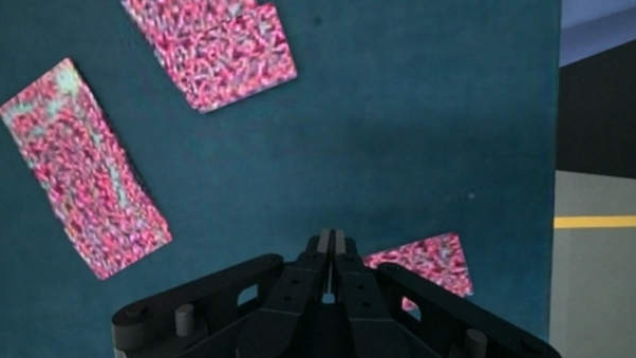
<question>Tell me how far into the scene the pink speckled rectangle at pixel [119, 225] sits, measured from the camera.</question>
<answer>22 centimetres</answer>
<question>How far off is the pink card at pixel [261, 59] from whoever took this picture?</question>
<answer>19 centimetres</answer>
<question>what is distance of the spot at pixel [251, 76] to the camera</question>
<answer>19 centimetres</answer>
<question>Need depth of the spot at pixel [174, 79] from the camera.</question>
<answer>20 centimetres</answer>
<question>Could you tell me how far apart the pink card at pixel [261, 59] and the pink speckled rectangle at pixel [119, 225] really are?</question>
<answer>20 centimetres</answer>
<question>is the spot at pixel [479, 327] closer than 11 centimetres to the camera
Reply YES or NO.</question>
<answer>YES</answer>
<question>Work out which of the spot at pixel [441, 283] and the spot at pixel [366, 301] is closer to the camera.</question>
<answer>the spot at pixel [366, 301]</answer>
